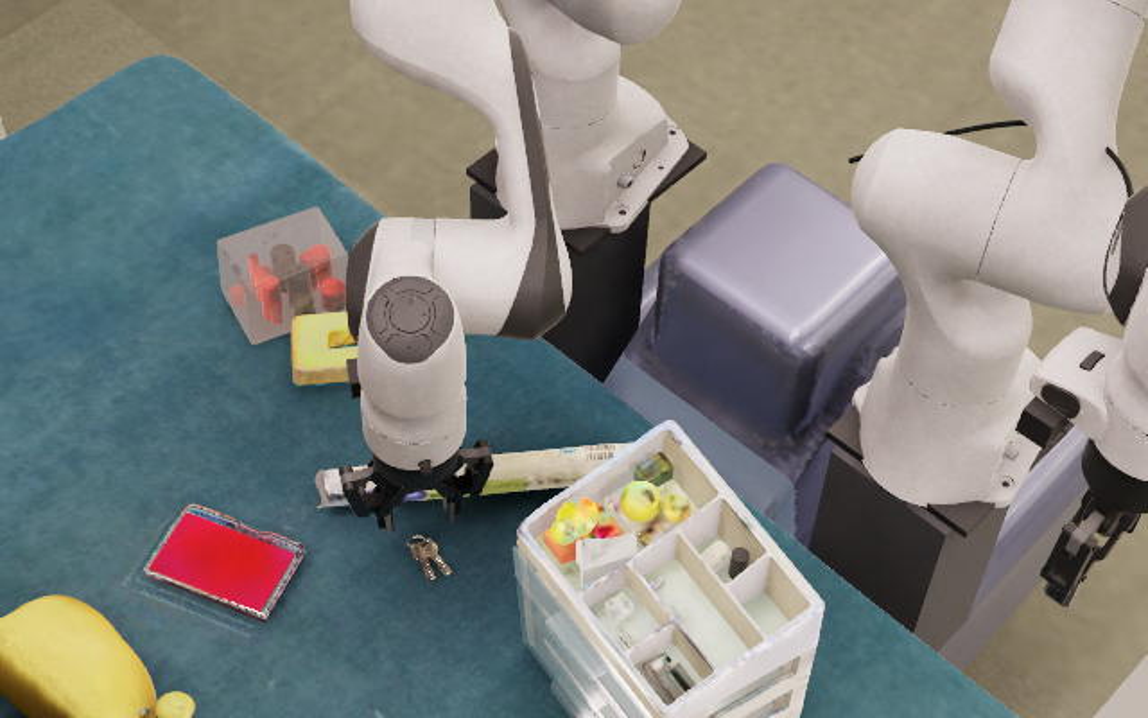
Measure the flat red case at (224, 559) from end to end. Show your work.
Actual span ≈ 12.8 cm
Endpoints: (166, 536), (288, 585)
Apparent span = √((288 - 166)² + (585 - 536)²) = 131 px
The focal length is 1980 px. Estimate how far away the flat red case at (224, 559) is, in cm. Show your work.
Depth = focal length × actual span / apparent span = 1980 × 12.8 / 131 = 193.5 cm
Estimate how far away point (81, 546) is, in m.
1.85
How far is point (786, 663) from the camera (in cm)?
164.9
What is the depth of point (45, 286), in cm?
203.9
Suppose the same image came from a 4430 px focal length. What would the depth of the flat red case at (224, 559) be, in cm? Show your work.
Depth = focal length × actual span / apparent span = 4430 × 12.8 / 131 = 432.9 cm
